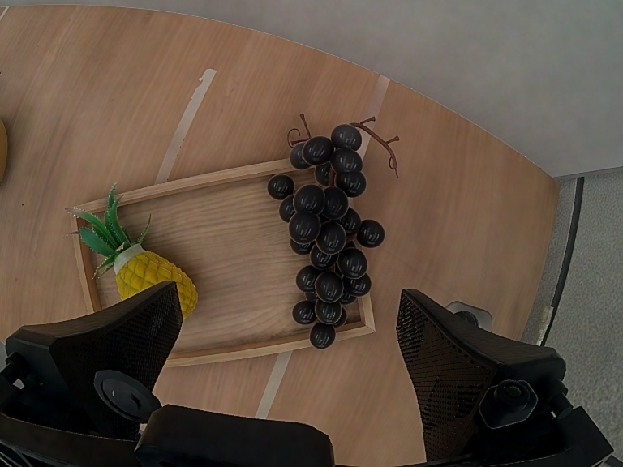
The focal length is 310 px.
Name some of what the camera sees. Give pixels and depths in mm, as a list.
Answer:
- yellow pineapple (124,256): 207 mm
- black grapes (326,245): 194 mm

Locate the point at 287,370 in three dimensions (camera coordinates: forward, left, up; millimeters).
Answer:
(271, 23, -131)

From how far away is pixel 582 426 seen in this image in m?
0.044

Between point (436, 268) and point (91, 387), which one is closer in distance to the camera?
point (91, 387)

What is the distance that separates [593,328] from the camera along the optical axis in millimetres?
204

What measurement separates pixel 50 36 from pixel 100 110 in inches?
6.83

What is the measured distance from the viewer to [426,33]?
19.2 cm

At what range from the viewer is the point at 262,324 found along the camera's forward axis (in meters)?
0.258

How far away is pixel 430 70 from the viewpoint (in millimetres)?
237

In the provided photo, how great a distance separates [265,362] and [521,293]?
0.974 ft

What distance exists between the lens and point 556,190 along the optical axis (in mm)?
305

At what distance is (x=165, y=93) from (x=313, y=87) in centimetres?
14.6

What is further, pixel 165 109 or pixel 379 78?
pixel 379 78

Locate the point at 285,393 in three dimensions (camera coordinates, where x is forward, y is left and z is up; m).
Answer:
(0.271, 0.026, -0.157)

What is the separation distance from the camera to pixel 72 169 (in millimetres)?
245

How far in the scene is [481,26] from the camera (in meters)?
0.157

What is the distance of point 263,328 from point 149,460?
246 millimetres

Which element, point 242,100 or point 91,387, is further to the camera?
point 242,100
